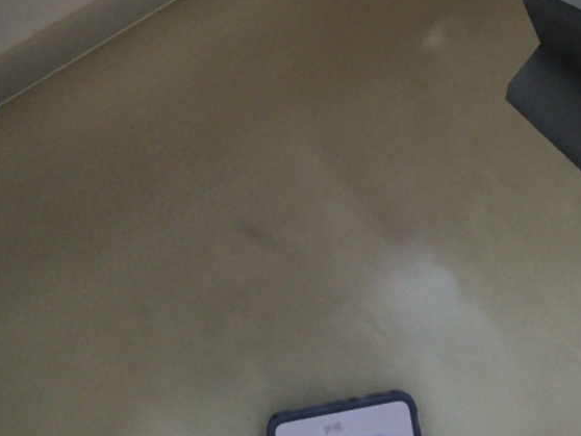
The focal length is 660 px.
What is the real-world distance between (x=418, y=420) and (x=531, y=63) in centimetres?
26.1

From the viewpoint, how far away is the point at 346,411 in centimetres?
33.5

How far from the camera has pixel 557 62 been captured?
10.8cm

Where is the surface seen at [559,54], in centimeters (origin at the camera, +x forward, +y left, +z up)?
(10.8, -4.4, 2.7)

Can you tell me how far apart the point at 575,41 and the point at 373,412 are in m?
0.27

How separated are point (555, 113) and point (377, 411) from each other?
0.26 metres

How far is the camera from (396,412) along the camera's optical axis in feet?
1.11

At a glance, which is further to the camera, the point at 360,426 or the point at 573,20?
the point at 360,426

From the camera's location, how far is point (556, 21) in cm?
10.0

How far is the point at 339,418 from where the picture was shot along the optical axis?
33.5 centimetres

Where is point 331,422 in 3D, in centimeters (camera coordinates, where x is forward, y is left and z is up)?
(33.5, -2.1, -10.5)

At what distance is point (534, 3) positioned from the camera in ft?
0.35

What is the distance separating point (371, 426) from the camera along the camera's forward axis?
33.7 centimetres

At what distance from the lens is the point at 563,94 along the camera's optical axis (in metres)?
0.10

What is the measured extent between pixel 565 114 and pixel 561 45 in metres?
0.01

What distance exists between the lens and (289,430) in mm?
332

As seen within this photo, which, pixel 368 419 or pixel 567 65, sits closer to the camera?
pixel 567 65

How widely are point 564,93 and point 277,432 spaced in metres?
0.27

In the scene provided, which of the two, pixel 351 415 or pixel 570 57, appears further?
pixel 351 415

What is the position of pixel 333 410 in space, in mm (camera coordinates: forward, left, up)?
(335, -22, -99)
